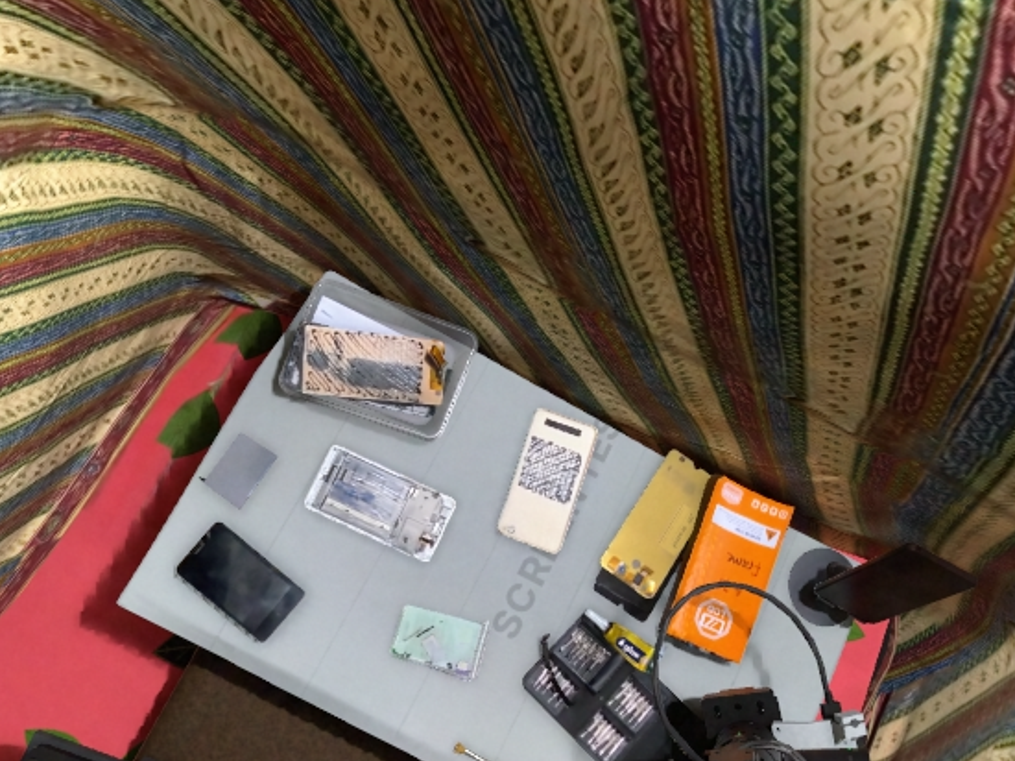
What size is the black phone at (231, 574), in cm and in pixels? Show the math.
True span ≈ 10.7 cm
Endpoints: (195, 544), (284, 618)
Span in the image = √((284 - 195)² + (618 - 544)²) = 116 px
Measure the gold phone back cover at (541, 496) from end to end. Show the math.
True span ≈ 13.7 cm
Endpoints: (526, 544), (568, 417)
Span in the image = √((568 - 526)² + (544 - 417)²) = 134 px
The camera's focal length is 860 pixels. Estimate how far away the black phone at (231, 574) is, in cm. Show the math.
Distance from the camera = focal length · true span / span in the image = 860 · 10.7 / 116 = 79.3 cm
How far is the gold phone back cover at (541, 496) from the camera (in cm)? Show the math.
Distance from the camera = focal length · true span / span in the image = 860 · 13.7 / 134 = 87.9 cm
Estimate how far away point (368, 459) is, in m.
0.856
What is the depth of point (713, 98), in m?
0.350
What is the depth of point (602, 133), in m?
0.401
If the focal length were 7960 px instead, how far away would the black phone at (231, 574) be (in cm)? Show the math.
Distance from the camera = focal length · true span / span in the image = 7960 · 10.7 / 116 = 734.2 cm
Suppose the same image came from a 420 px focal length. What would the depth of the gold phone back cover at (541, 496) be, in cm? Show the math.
Distance from the camera = focal length · true span / span in the image = 420 · 13.7 / 134 = 42.9 cm
